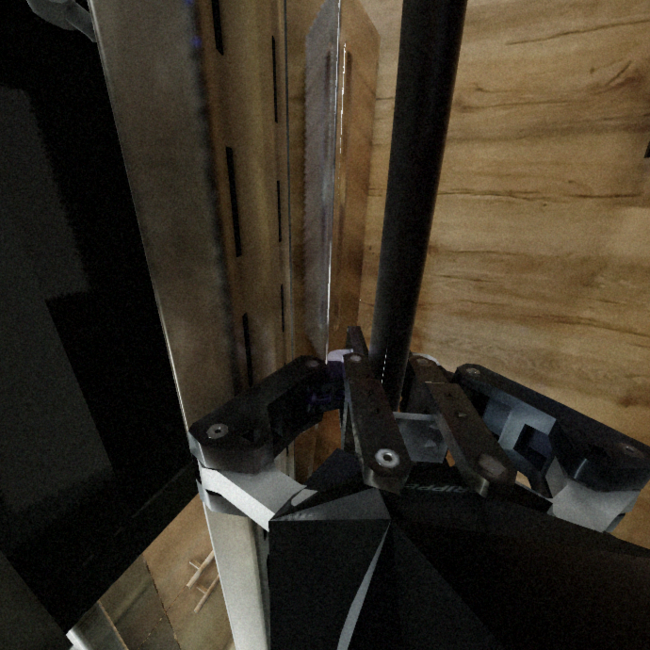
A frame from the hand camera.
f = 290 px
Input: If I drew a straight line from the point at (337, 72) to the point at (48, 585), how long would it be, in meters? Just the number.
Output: 0.814
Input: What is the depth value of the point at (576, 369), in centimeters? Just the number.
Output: 77.1
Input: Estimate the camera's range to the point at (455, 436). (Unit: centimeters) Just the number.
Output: 7.7
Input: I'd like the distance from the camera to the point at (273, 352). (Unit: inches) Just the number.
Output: 5.6
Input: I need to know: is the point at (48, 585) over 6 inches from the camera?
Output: yes
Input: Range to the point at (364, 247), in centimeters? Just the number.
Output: 89.1
